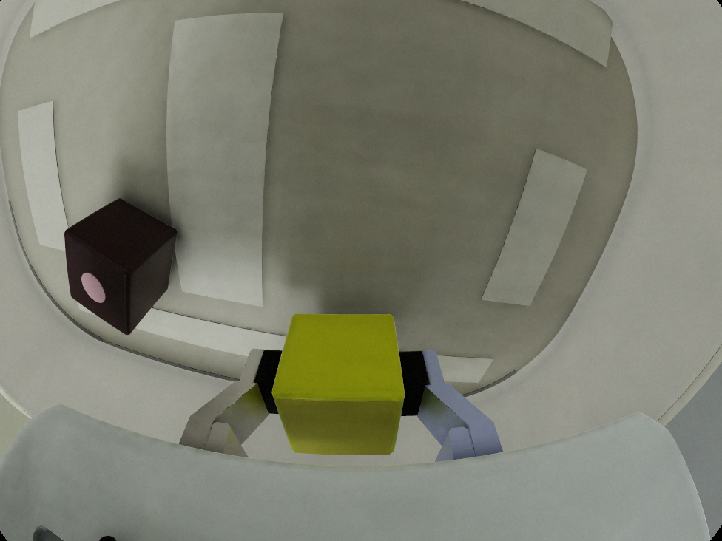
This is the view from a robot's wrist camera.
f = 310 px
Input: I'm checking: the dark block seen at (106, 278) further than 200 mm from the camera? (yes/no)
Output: no
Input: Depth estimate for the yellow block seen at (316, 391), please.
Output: 7.6 cm
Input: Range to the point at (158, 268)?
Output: 10.6 cm
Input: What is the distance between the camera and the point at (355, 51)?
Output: 8.1 cm
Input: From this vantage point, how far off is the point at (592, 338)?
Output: 12.0 cm
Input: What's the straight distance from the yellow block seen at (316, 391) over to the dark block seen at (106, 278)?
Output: 8.4 cm
